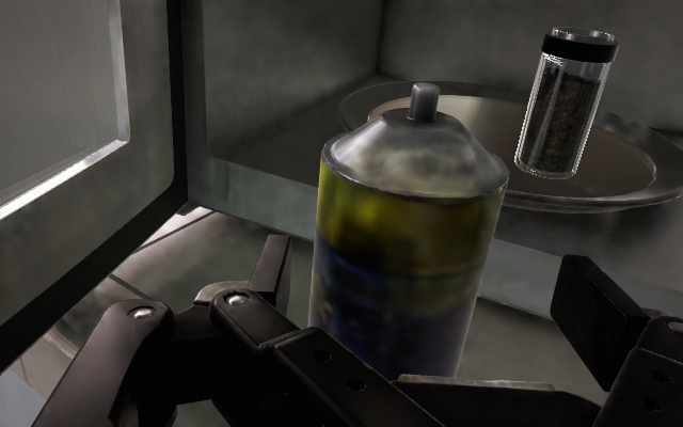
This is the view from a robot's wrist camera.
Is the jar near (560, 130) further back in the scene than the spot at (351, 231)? yes
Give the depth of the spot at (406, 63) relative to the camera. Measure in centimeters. About 61.5 cm from the camera.
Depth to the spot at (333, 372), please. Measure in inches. Looks like 3.4 in.
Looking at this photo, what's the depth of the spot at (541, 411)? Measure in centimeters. It's roughly 9.1 cm from the lens.
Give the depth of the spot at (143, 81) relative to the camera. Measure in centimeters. Roughly 29.7 cm from the viewpoint.
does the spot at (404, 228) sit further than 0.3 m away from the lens no
